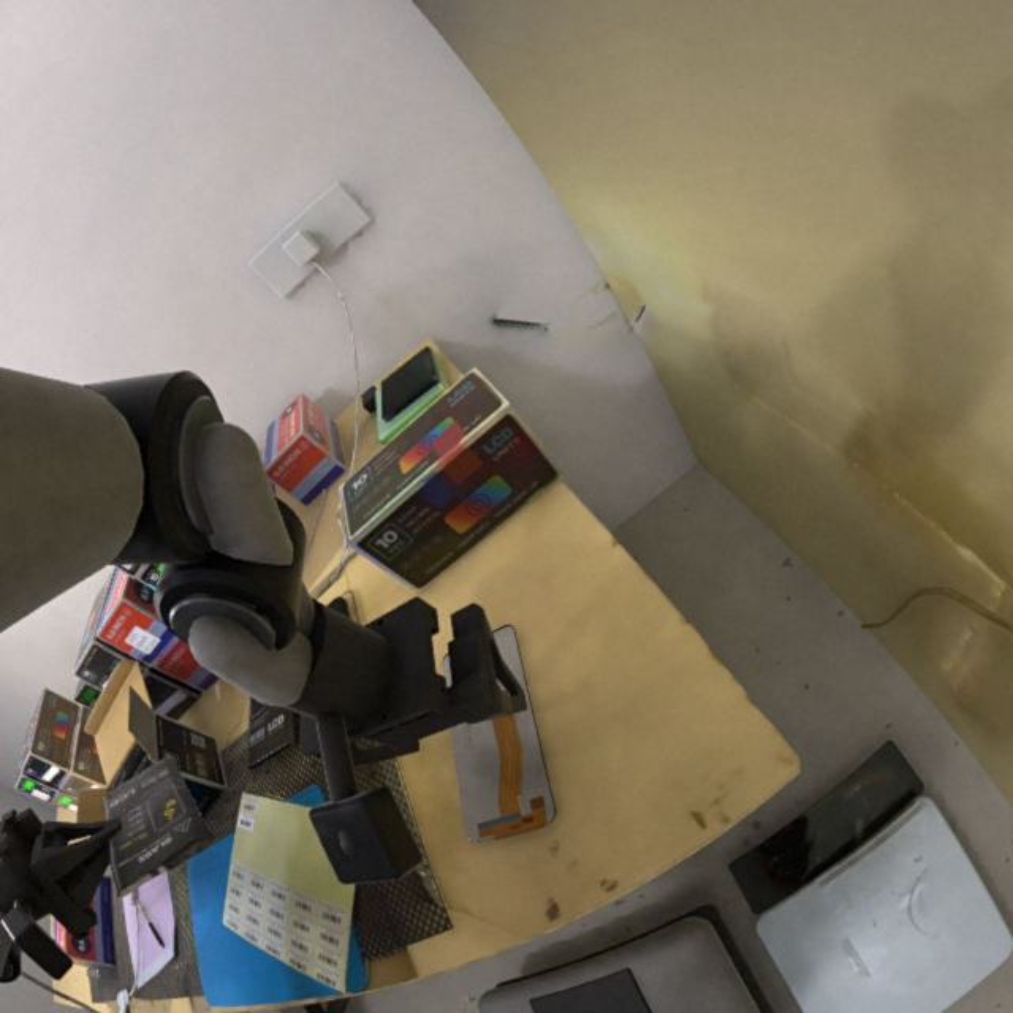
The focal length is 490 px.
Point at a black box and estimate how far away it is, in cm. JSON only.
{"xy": [48, 714], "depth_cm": 63.7}
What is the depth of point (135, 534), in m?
0.115
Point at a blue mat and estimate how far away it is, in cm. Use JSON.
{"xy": [227, 958], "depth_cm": 30.1}
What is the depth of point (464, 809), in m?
0.304
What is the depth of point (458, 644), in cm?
25.3
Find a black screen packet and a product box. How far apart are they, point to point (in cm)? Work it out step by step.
Black screen packet: pixel (154, 842), depth ≈ 22.3 cm
Product box: pixel (456, 466), depth ≈ 40.2 cm
Offset across the image ≈ 33.5 cm
Depth offset = 40.2 - 22.3 = 17.9 cm
Distance = √(offset across the image² + depth offset²) = √(33.5² + 17.9²) = 38.0 cm
